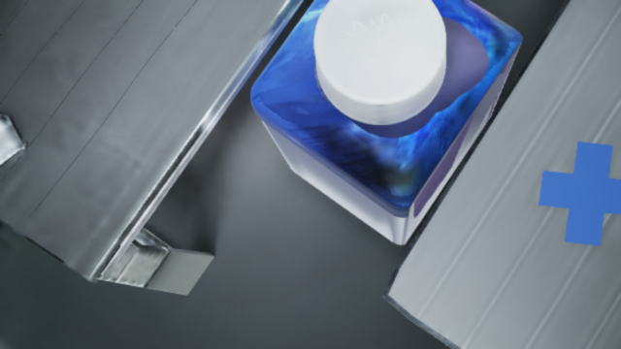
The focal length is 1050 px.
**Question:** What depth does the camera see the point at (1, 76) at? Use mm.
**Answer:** 348 millimetres

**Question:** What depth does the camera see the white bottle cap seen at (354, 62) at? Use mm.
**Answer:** 305 millimetres

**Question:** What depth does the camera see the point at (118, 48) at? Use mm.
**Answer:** 347 millimetres

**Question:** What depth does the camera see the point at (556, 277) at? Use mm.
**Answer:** 322 millimetres

